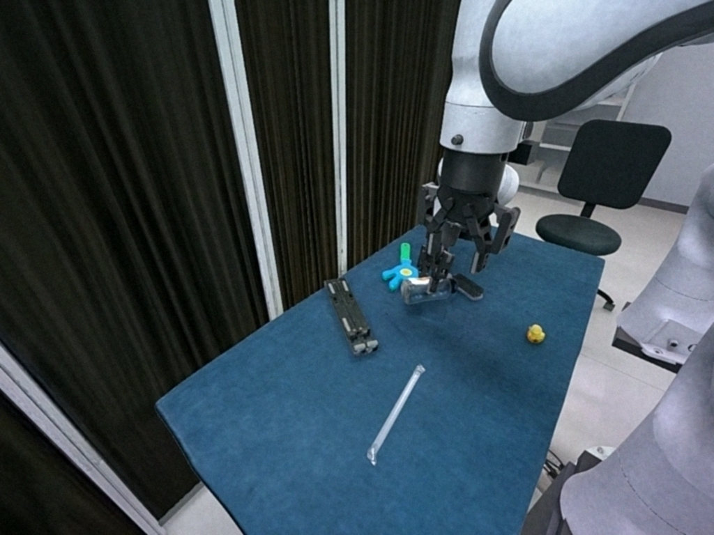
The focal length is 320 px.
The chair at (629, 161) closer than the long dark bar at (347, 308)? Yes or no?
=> no
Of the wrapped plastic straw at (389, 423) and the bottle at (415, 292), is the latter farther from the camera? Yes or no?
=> yes
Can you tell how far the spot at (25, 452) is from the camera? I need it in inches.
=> 24.3 inches.
